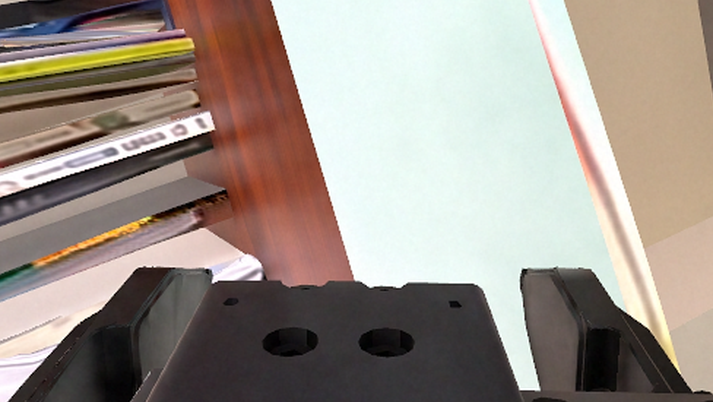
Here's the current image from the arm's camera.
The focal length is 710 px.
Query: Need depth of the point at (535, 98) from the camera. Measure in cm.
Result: 17cm or so.
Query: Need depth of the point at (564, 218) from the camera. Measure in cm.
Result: 18cm or so.
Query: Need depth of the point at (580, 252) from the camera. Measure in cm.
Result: 18cm or so.
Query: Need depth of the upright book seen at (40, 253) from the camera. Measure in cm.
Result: 54cm or so.
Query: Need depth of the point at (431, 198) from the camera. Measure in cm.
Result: 24cm or so.
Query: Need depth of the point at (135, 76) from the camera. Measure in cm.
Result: 53cm or so.
